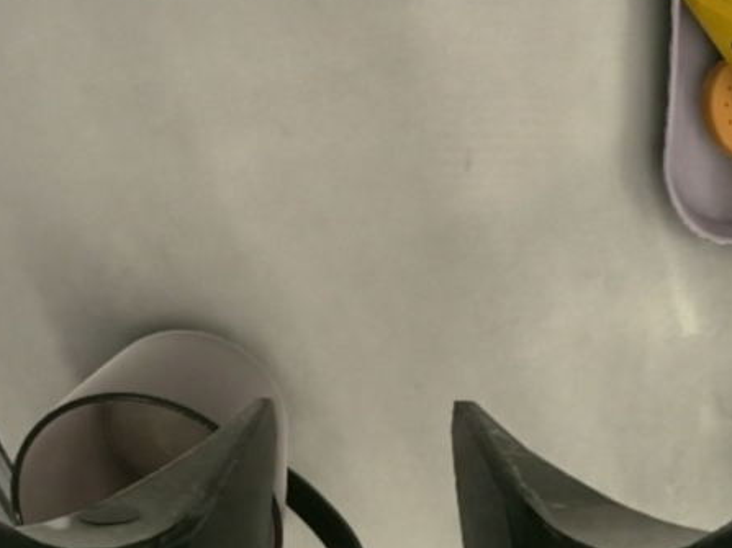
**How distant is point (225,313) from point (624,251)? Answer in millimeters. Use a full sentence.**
Point (225,313) lies at a distance from point (624,251) of about 172 millimeters.

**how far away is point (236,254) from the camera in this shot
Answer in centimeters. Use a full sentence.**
Measured from the camera, point (236,254) is 25.3 centimeters away.

